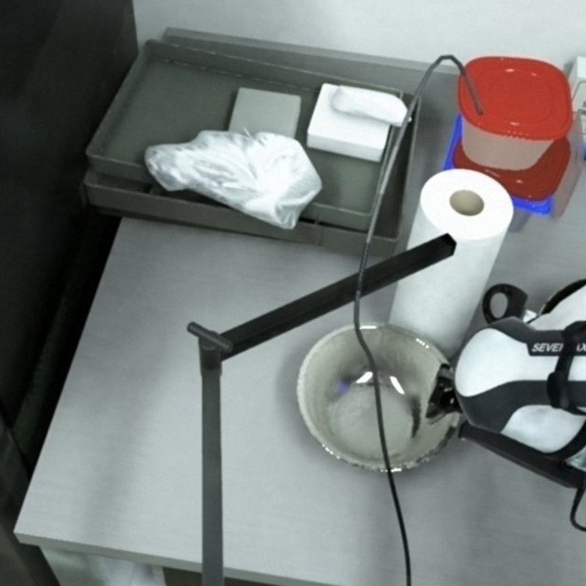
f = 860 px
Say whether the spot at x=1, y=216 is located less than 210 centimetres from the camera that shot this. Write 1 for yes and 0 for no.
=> 1
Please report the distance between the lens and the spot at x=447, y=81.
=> 136 centimetres.
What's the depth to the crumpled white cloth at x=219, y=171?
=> 114 centimetres.
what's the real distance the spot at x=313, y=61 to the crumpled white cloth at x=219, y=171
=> 34 centimetres.
